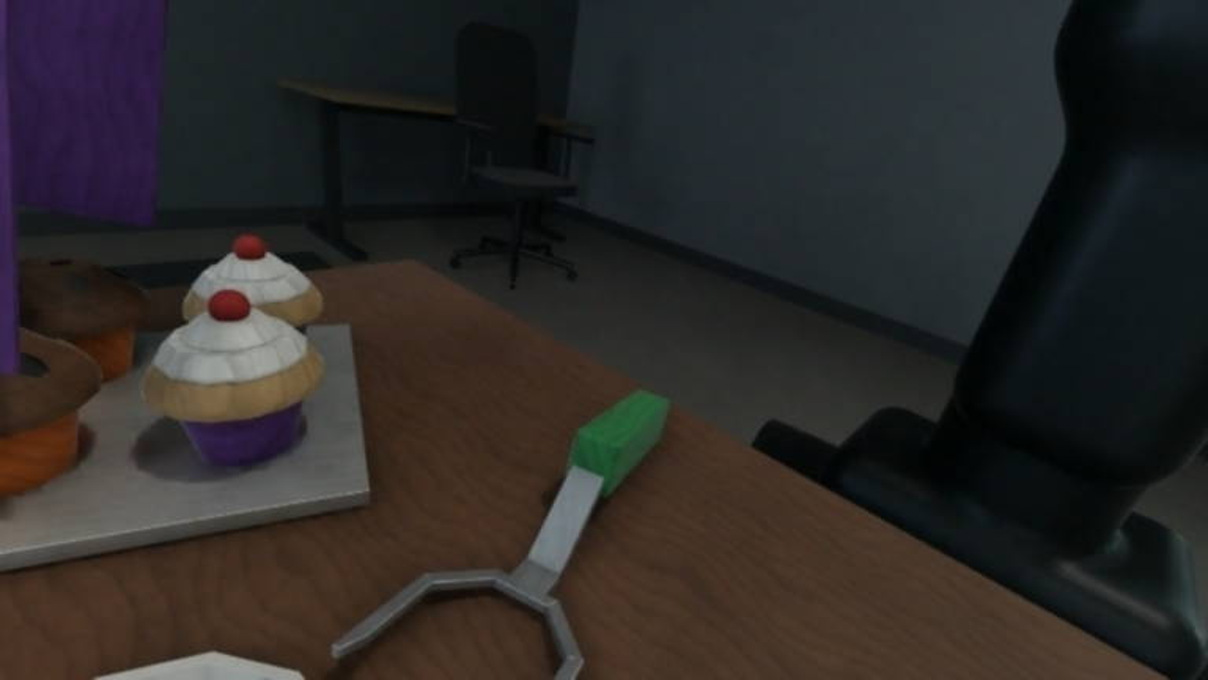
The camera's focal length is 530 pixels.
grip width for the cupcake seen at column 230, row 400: 1.9 inches
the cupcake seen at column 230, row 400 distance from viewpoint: 6.0 inches
